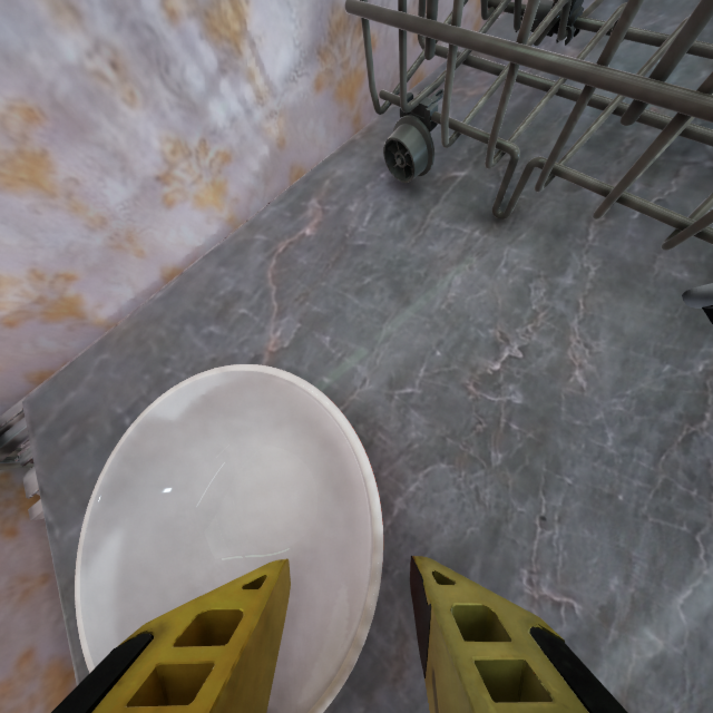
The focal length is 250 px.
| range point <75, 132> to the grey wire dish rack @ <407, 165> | 19 cm |
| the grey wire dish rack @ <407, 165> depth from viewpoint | 17 cm |
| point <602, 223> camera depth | 15 cm |
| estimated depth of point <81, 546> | 10 cm |
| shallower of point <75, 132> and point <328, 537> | point <328, 537> |
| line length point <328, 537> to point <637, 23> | 41 cm |
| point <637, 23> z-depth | 19 cm |
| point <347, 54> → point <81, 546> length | 33 cm |
